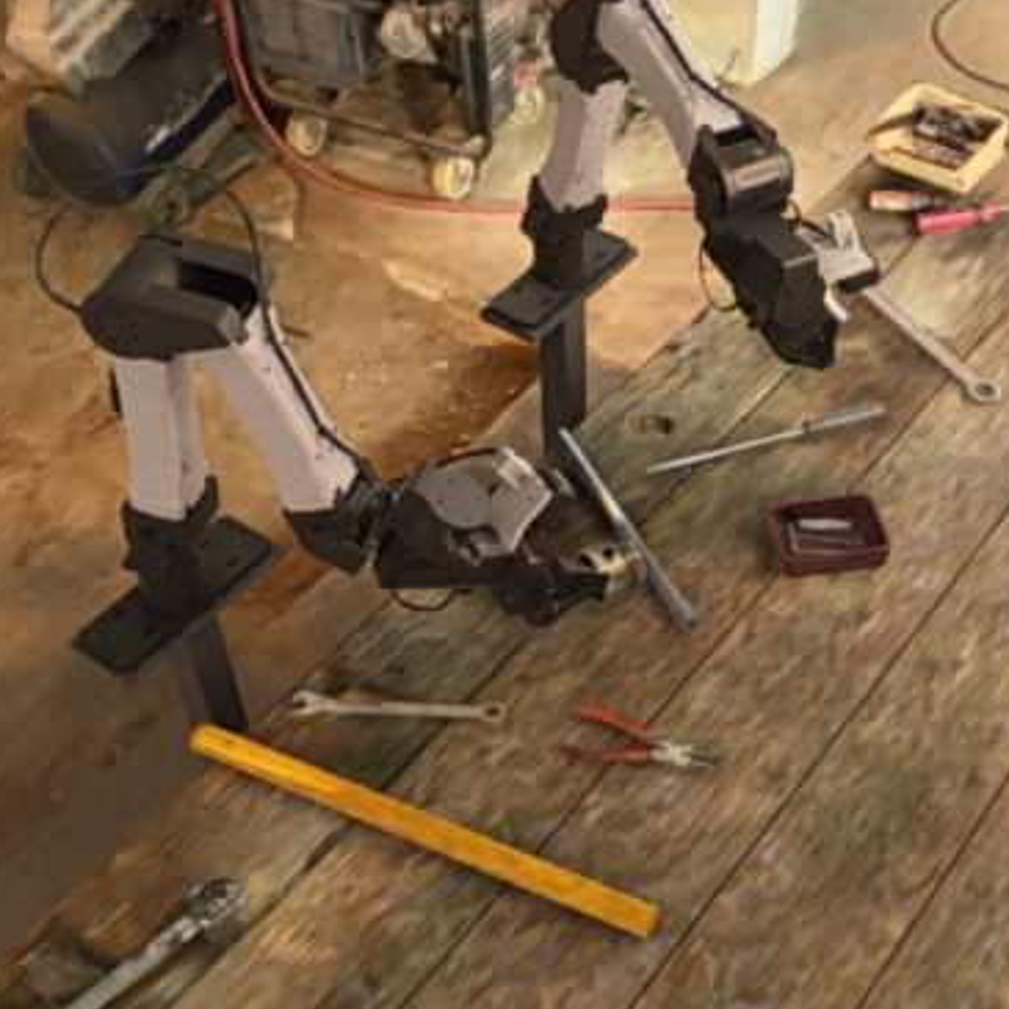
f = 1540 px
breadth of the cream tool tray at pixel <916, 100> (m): 0.16
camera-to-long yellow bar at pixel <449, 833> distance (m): 1.28
